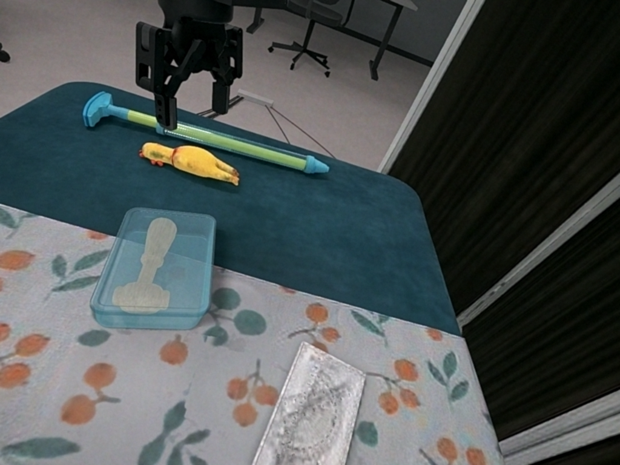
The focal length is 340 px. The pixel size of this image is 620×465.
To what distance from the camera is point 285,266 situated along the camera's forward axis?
1.517 feet

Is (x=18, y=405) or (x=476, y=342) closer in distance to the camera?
(x=18, y=405)

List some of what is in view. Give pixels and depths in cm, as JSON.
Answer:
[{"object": "yellow rubber chicken toy", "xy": [210, 168], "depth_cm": 51.8}, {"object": "toy water pump", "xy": [188, 132], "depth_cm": 57.9}]

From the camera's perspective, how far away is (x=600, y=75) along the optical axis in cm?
63.9

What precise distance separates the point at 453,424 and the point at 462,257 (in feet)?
2.25

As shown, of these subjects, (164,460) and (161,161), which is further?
(161,161)

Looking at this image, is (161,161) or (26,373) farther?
(161,161)

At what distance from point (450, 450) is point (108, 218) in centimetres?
47.2

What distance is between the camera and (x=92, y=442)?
0.872ft

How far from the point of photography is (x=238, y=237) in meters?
0.47

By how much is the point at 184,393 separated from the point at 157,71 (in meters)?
0.31

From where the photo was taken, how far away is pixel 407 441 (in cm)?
34.2

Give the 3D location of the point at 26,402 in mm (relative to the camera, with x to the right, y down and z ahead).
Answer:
(-226, 136, 271)

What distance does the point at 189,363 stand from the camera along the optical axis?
33.1 centimetres

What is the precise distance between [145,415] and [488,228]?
0.88m

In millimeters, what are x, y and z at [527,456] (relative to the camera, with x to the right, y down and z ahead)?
(414, 428, 648)

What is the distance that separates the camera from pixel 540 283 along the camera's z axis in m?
0.88

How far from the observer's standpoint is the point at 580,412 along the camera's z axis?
22.43 inches
